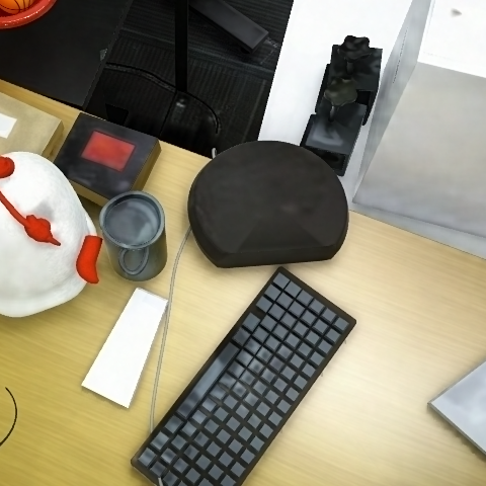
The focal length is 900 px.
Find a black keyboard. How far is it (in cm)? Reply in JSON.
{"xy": [285, 330], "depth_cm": 115.8}
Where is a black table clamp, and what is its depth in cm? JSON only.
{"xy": [338, 136], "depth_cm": 132.6}
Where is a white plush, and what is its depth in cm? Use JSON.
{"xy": [41, 253], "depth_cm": 105.2}
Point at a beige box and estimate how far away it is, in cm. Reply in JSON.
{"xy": [9, 123], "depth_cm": 123.6}
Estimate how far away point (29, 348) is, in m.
1.166
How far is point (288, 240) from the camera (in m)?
1.169
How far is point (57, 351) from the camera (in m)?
1.165
